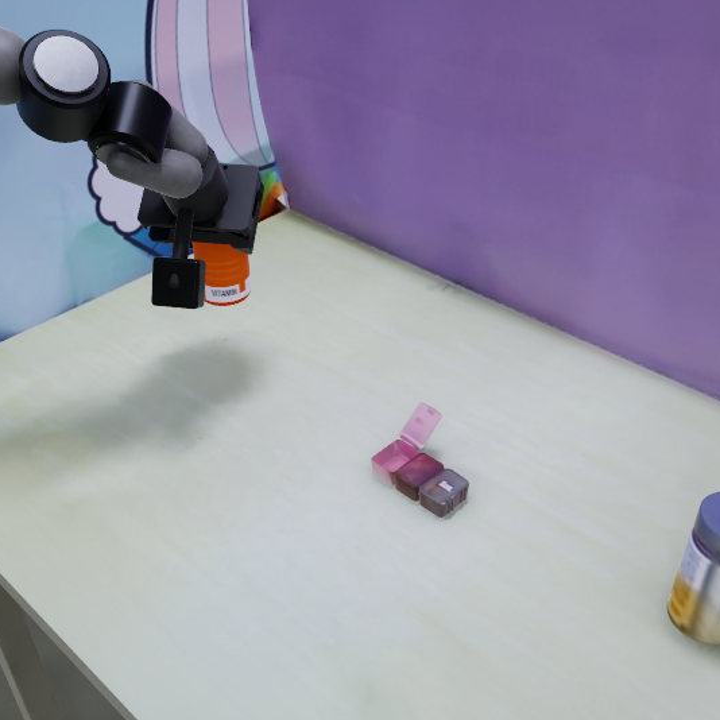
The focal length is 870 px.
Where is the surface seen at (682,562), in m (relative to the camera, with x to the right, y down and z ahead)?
(0.236, 0.149, 0.642)

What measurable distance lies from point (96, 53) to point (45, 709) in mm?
922

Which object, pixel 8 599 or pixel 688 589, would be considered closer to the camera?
pixel 688 589

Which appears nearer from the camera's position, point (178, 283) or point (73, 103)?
point (73, 103)

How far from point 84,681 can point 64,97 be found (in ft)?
3.749

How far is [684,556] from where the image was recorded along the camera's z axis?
0.640 metres

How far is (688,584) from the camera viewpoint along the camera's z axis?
0.636 m

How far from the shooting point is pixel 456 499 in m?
0.758

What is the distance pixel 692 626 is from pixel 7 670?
0.871 m

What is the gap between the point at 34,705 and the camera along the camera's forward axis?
1.159 m

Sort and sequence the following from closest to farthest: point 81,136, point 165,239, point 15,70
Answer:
1. point 15,70
2. point 81,136
3. point 165,239

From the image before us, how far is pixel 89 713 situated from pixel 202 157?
3.481 feet

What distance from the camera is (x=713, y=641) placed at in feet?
2.123

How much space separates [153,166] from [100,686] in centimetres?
39.9

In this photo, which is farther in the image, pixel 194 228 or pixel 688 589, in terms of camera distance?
pixel 194 228

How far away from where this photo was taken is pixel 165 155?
2.281 ft

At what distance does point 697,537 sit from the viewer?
2.028ft

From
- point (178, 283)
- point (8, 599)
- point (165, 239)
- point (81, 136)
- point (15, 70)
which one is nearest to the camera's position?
point (15, 70)

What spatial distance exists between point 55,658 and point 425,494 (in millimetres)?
1026

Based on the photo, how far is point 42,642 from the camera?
1.520 meters

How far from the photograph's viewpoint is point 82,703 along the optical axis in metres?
1.424

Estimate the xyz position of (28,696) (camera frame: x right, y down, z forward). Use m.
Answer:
(-0.442, 0.449, 1.144)

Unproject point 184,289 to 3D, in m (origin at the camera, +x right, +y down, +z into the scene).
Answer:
(-0.149, -0.060, 0.737)
